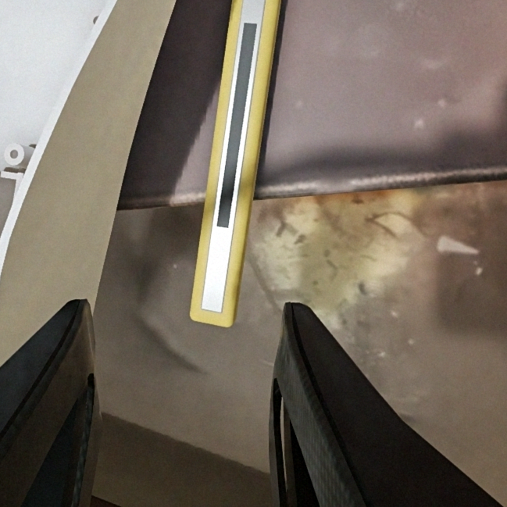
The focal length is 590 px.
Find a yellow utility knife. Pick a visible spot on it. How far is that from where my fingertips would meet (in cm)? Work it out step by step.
Where the fingertips would meet: at (182, 333), depth: about 10.0 cm
Yellow utility knife: at (243, 78), depth: about 16.1 cm
Forward = object depth - fingertip depth = 16.1 - 10.0 = 6.1 cm
Right of the fingertips: about 1.3 cm
Down from the fingertips: about -5.6 cm
Straight-line distance = sqrt(forward^2 + right^2 + down^2) = sqrt(6.1^2 + 1.3^2 + (-5.6)^2) = 8.4 cm
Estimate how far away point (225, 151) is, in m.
0.163
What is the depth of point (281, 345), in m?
0.091
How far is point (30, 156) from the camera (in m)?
0.163
